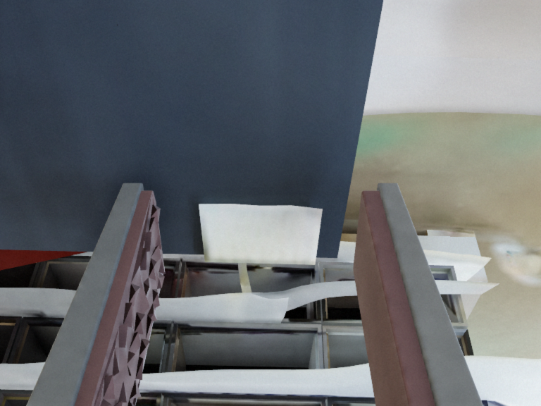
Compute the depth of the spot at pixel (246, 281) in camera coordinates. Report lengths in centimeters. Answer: 86.7 centimeters, roughly.
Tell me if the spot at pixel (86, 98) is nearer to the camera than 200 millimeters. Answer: yes
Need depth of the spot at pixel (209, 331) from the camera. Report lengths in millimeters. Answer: I'd estimate 864 millimeters.
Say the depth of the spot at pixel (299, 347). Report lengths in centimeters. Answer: It's 89.7 centimeters away.
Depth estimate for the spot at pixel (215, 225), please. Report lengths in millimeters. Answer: I'd estimate 122 millimeters.
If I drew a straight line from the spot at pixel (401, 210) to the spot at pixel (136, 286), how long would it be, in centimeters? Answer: 4.5 centimeters
